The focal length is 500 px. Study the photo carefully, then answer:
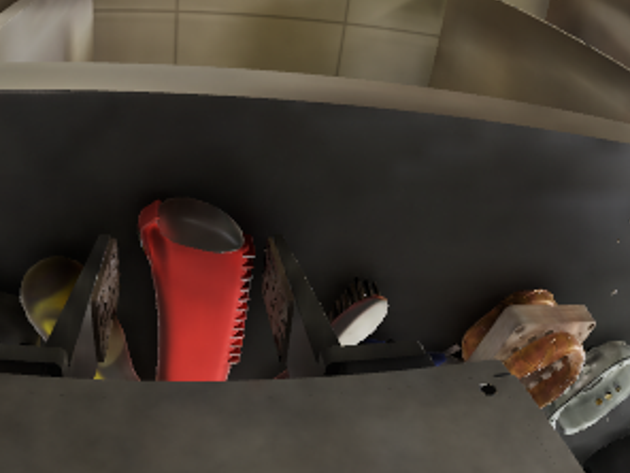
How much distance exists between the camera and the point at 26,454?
7.2cm

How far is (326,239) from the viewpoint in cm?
20.9

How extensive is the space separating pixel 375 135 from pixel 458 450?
0.397 feet

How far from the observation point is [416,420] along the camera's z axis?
96 millimetres

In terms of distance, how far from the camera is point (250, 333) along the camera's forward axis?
236 millimetres

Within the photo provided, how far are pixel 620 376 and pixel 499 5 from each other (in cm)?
58.7

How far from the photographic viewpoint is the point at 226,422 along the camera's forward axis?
90mm

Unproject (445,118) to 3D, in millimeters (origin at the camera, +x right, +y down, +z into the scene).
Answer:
(51, -43, 184)

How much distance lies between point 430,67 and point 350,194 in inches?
32.90

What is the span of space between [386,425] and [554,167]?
166 mm

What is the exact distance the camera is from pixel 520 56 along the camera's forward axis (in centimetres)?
68.0

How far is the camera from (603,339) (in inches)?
12.96

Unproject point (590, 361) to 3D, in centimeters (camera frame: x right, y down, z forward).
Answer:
(19.9, 8.8, 31.6)

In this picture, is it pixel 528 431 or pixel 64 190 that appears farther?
pixel 64 190

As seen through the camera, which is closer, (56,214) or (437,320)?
(56,214)

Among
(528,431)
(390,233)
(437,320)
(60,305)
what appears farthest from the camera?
(437,320)

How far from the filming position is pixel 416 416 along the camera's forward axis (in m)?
0.097
